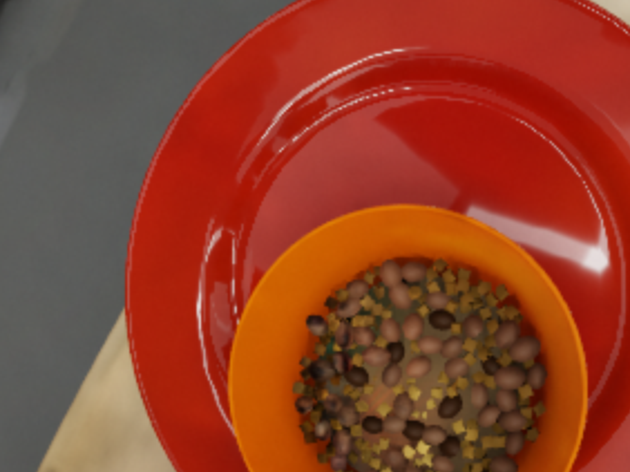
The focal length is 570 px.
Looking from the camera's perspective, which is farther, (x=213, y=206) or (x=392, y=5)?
(x=213, y=206)

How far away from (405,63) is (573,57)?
68 mm

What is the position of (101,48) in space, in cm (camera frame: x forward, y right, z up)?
(169.0, -67.5, 61.8)

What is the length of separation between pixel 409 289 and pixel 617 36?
123mm

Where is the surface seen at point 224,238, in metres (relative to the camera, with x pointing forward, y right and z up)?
(0.251, -0.040, -0.001)

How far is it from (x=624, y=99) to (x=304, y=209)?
0.137 meters

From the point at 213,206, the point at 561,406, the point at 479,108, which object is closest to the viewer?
the point at 561,406

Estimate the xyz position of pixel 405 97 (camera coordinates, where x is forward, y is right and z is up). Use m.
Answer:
(0.232, 0.038, 0.058)

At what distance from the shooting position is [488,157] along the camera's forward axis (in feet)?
0.707

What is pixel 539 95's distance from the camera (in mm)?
204

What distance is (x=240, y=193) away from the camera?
25.0cm

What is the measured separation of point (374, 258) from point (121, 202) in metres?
1.477

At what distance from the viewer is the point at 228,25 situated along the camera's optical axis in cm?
150.6

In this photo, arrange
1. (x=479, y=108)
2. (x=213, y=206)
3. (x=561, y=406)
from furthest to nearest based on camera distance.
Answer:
(x=213, y=206)
(x=479, y=108)
(x=561, y=406)

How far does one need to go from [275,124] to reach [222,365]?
107 mm

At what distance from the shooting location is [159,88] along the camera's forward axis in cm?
157.0

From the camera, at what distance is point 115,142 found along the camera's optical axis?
1610 millimetres

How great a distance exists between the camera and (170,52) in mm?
1573

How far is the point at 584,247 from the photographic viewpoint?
0.198 meters

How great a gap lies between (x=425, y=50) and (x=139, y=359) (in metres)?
0.180

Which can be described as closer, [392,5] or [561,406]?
[561,406]

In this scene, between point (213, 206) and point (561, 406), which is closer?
point (561, 406)

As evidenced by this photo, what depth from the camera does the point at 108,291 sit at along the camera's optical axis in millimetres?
1551
